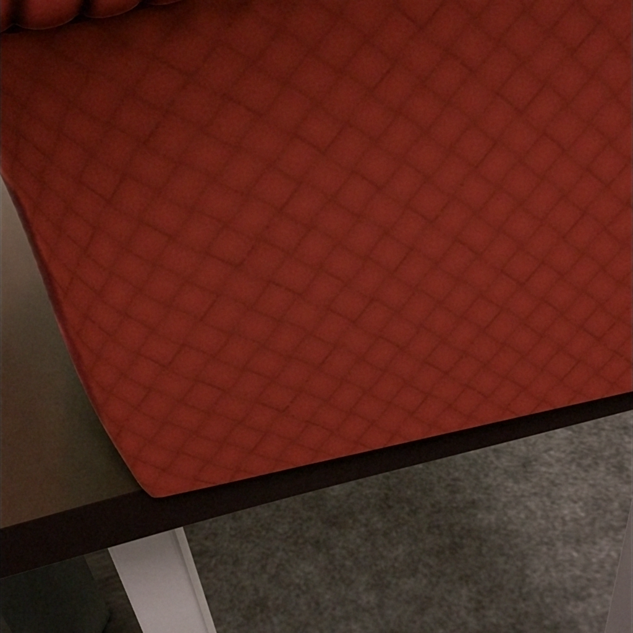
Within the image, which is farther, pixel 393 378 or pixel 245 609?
pixel 245 609

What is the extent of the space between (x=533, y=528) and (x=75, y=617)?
0.64m

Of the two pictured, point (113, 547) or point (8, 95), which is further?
point (113, 547)

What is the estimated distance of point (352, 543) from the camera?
3.652ft

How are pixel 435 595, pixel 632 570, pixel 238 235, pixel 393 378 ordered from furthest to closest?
pixel 435 595, pixel 632 570, pixel 393 378, pixel 238 235

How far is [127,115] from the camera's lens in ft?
0.60

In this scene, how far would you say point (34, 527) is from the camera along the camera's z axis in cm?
26.7

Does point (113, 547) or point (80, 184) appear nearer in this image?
point (80, 184)

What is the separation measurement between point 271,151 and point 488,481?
1057 mm

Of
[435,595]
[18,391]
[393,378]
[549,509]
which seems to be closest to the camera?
[393,378]

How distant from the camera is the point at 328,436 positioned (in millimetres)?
267

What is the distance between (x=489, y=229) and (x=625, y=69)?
2.33 inches

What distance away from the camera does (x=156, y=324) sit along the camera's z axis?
22.6 cm

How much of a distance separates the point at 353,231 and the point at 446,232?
3.0 cm

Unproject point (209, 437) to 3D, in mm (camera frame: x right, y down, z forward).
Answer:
(-36, 41, 255)

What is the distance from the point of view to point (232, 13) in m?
0.17

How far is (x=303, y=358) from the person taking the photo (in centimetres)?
24.6

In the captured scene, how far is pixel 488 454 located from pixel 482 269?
3.391 feet

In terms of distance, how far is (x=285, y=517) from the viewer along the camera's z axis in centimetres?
116.5

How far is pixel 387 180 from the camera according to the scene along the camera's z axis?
22.1 cm

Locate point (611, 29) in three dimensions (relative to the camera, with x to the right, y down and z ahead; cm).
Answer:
(8.2, -7.9, 21.0)

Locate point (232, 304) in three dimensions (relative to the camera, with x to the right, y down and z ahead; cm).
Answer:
(-2.5, -0.4, 22.8)

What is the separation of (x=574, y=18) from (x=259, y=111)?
89mm
